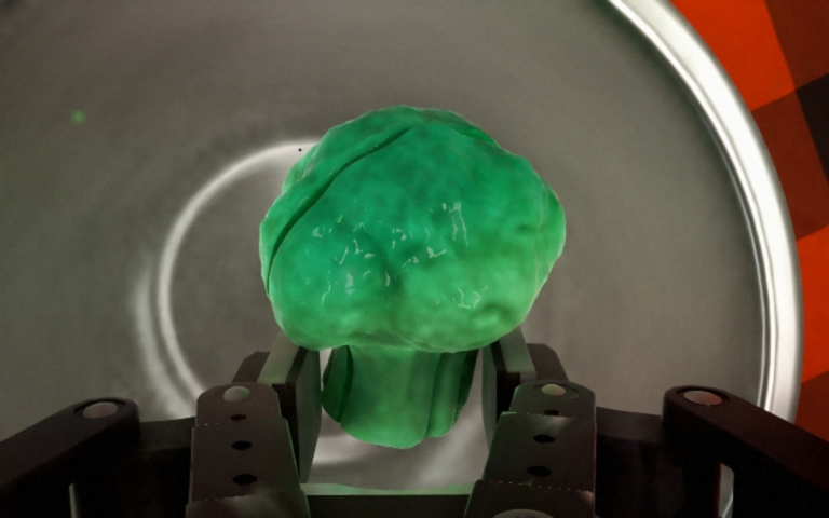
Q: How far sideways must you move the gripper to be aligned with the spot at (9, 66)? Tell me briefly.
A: Maybe 7.6 centimeters left.
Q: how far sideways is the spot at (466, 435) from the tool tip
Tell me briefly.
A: For the spot at (466, 435): 1.7 centimeters right.
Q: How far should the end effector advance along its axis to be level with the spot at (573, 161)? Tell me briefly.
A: About 4.5 centimeters, forward only.
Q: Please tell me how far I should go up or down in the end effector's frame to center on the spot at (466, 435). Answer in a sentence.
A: Go 4.6 centimeters down.
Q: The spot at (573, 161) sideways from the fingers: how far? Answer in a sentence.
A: That's 4.1 centimeters right.
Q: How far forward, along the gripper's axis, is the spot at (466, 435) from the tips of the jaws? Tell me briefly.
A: Around 6.3 centimeters to go.
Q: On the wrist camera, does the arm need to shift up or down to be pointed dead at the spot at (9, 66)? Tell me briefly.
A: Up from the camera's view.
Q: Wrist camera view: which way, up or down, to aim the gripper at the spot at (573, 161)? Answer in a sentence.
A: Go up to aim at the spot at (573, 161).
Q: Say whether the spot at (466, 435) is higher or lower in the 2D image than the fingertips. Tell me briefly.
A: The spot at (466, 435) is lower in the 2D image.
